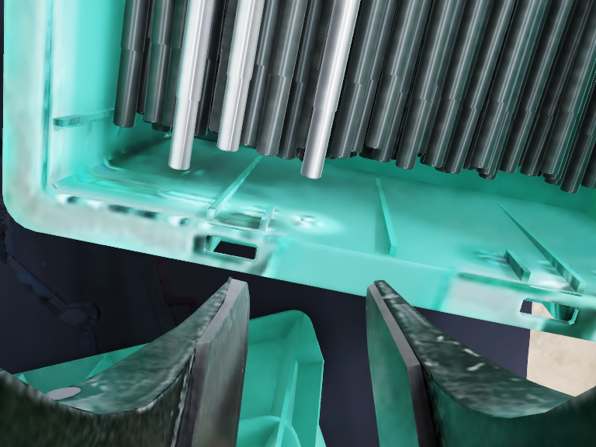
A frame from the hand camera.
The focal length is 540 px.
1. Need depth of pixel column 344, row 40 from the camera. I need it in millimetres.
223 mm
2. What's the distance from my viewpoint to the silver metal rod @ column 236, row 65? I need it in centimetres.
21.8 cm
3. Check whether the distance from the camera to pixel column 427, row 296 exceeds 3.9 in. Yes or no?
yes
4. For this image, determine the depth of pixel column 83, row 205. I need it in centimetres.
21.3 cm
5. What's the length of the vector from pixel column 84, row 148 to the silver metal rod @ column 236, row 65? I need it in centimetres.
7.8 cm
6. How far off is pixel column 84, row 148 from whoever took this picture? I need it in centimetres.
23.9 cm
